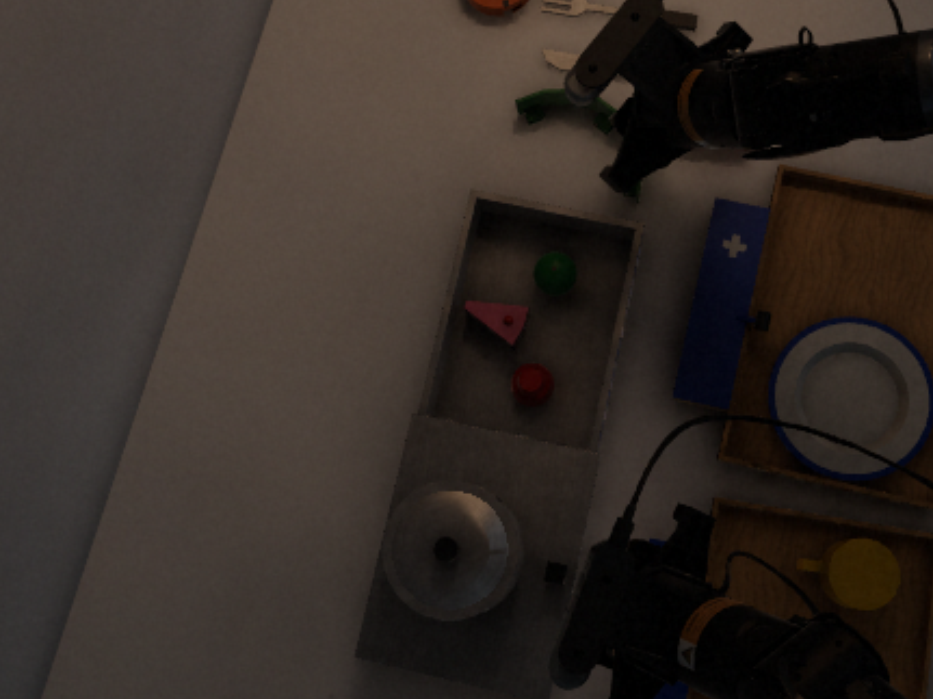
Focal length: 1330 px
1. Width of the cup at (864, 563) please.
From the image, the width of the cup at (864, 563) is estimated at 5.3 cm.
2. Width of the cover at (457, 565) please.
From the image, the width of the cover at (457, 565) is estimated at 9.3 cm.
